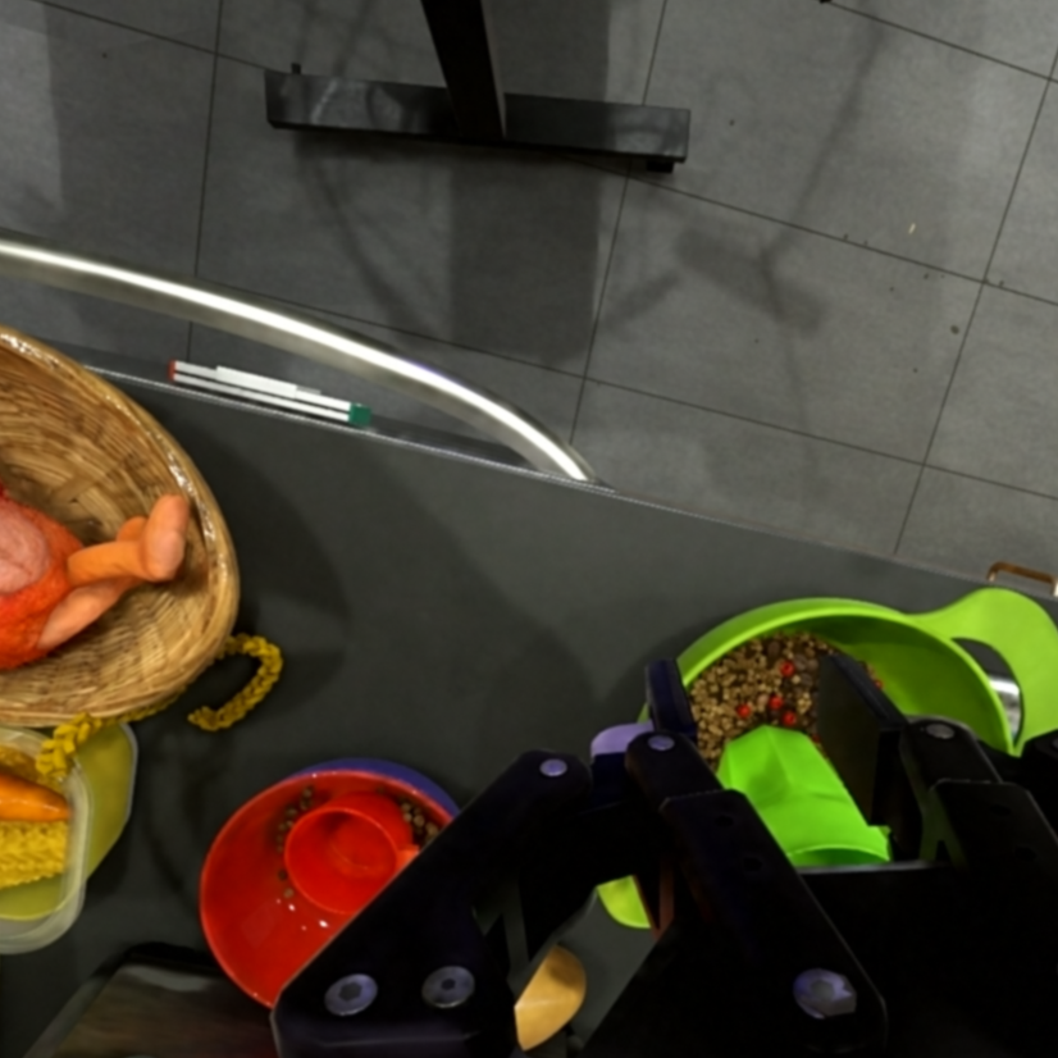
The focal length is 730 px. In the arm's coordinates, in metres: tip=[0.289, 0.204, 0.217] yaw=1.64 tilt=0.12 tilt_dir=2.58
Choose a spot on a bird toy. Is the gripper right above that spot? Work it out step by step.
Bird toy: pixel (49, 594)
Going straight down, the gripper lands at: (632, 551)
Error right in the image: about -0.260 m
Error up in the image: about 0.003 m
Image right, in the arm's axes = (cos(yaw), sin(yaw)) = (cos(1.64), sin(1.64)) = (-0.069, 0.998)
Image up, in the arm's axes = (-sin(yaw), cos(yaw)) = (-0.998, -0.069)
Move = error right * image right + error up * image up = -0.260 * (-0.069, 0.998) + 0.003 * (-0.998, -0.069) = (0.015, -0.260) m
Target = tip + move = (0.289, 0.204) + (0.015, -0.260) = (0.304, -0.056) m
Distance to move = sqrt(0.015^2 + (-0.260)^2) = 0.260 m
Lined up (within 0.02 m)? 0.260 >= 0.02, so no
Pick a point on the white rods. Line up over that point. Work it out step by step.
White rods: pixel (272, 391)
Going straight down, the gripper lands at: (632, 551)
Error right in the image: about -0.190 m
Error up in the image: about 0.091 m
Image right, in the arm's axes = (cos(yaw), sin(yaw)) = (cos(1.64), sin(1.64)) = (-0.069, 0.998)
Image up, in the arm's axes = (-sin(yaw), cos(yaw)) = (-0.998, -0.069)
Move = error right * image right + error up * image up = -0.190 * (-0.069, 0.998) + 0.091 * (-0.998, -0.069) = (-0.078, -0.196) m
Target = tip + move = (0.289, 0.204) + (-0.078, -0.196) = (0.211, 0.008) m
Distance to move = sqrt((-0.078)^2 + (-0.196)^2) = 0.211 m
Lined up before moving (within 0.02 m)? 0.211 >= 0.02, so no
